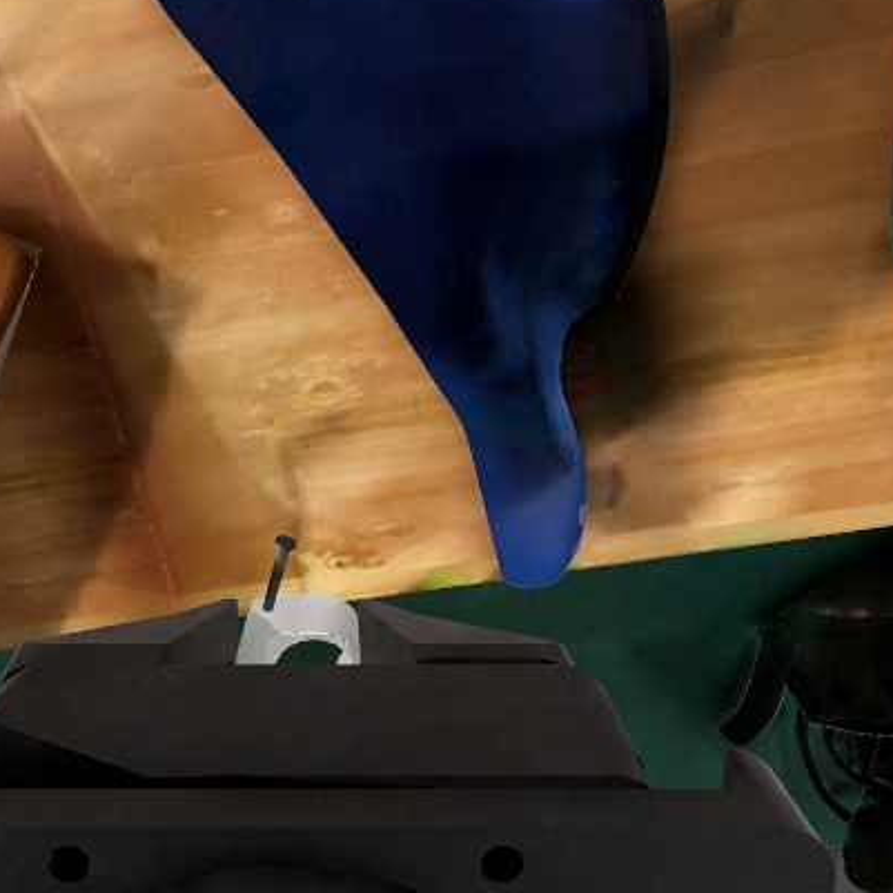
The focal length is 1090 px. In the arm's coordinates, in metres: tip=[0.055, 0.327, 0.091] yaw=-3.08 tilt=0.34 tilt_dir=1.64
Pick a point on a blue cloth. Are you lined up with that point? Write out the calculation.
Blue cloth: pixel (537, 116)
Going straight down, the gripper lands at: (300, 281)
Offset right in the image ≈ 0.061 m
Offset up in the image ≈ 0.053 m
Image right, in the arm's axes = (cos(yaw), sin(yaw)) = (cos(-3.08), sin(-3.08)) = (-0.998, -0.062)
Image up, in the arm's axes = (-sin(yaw), cos(yaw)) = (0.062, -0.998)
Move = offset right × image right + offset up × image up = 0.061 × (-0.998, -0.062) + 0.053 × (0.062, -0.998) = (-0.058, -0.057) m
Goal = tip + move = (0.055, 0.327) + (-0.058, -0.057) = (-0.003, 0.270) m
Distance to move = √((-0.058)² + (-0.057)²) = 0.081 m
Lined up (within 0.02 m)? 0.081 ≥ 0.02, so no
